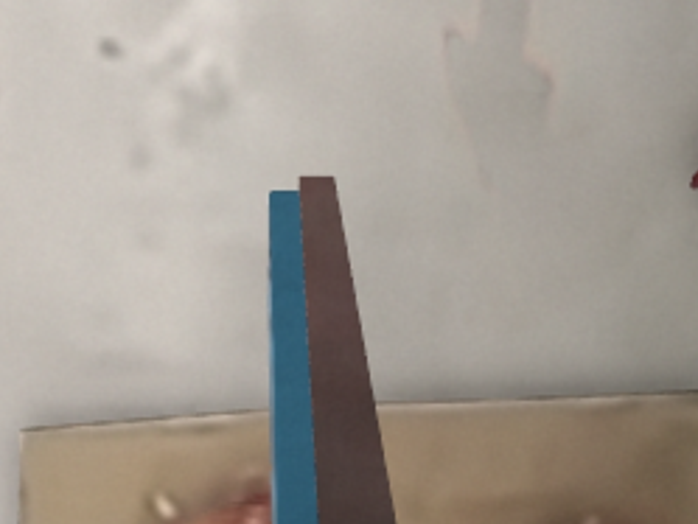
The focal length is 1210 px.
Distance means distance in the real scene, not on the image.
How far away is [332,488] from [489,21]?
14.4 cm

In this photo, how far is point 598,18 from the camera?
0.220 m

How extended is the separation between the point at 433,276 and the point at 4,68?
0.286ft

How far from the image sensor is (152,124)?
0.709ft

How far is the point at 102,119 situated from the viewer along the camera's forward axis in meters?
0.215

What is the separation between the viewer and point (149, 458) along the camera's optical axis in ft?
0.728

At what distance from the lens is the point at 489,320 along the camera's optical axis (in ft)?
0.744

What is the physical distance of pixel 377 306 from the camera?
225 millimetres

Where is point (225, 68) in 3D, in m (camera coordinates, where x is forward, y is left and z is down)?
(0.216, 0.022, -0.035)

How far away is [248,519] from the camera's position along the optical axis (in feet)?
0.711

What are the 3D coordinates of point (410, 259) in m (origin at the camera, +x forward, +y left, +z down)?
(0.224, -0.011, -0.001)

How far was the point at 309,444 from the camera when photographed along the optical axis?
0.094 m

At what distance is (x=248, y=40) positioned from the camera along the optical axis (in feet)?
0.706

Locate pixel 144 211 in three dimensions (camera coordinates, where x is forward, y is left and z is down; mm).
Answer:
(219, 38, -9)
